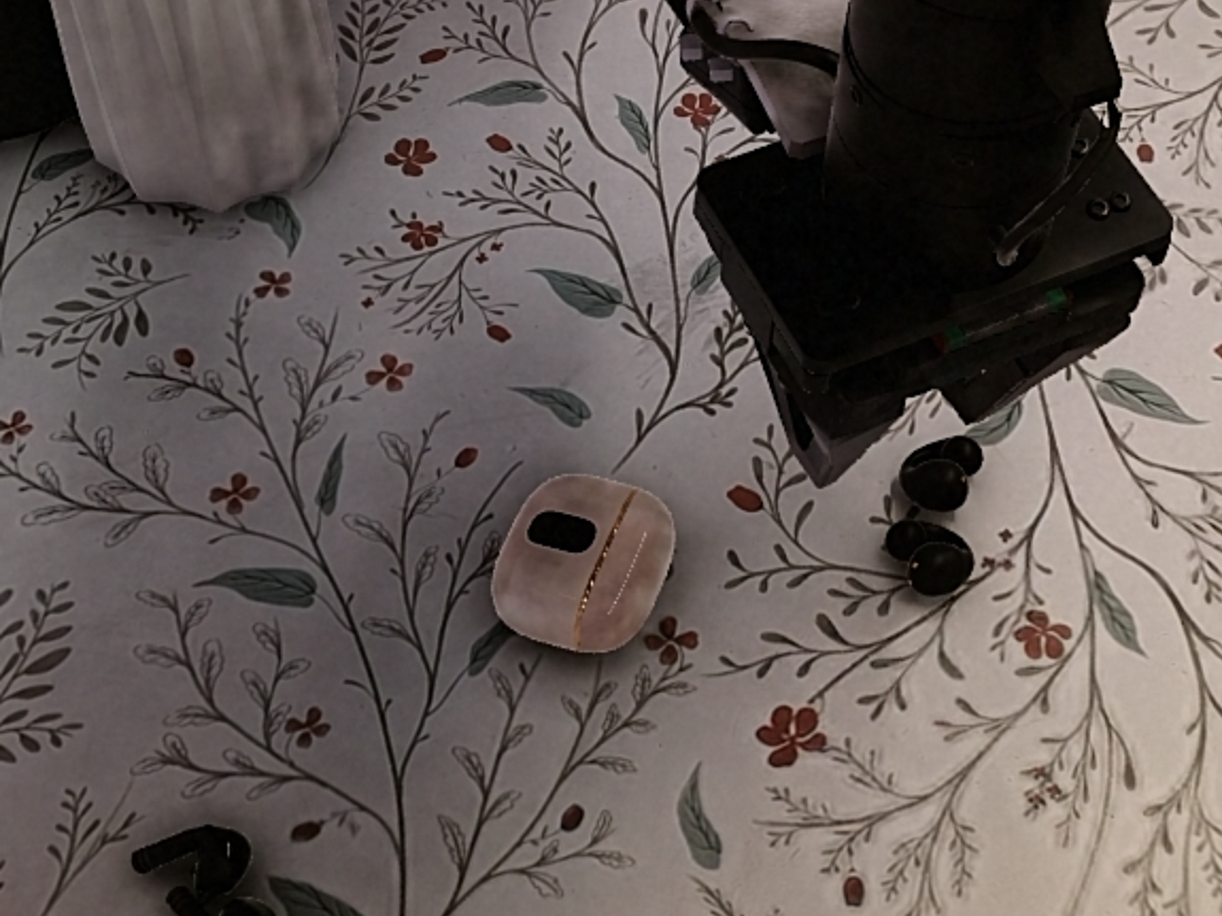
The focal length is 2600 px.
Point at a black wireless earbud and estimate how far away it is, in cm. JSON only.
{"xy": [942, 477], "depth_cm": 74.4}
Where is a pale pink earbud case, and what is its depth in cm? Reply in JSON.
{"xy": [568, 536], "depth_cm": 72.6}
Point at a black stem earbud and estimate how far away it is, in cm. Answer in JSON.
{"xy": [232, 853], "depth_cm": 67.9}
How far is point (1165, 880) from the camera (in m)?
0.679
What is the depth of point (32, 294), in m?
0.822
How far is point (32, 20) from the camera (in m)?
0.836
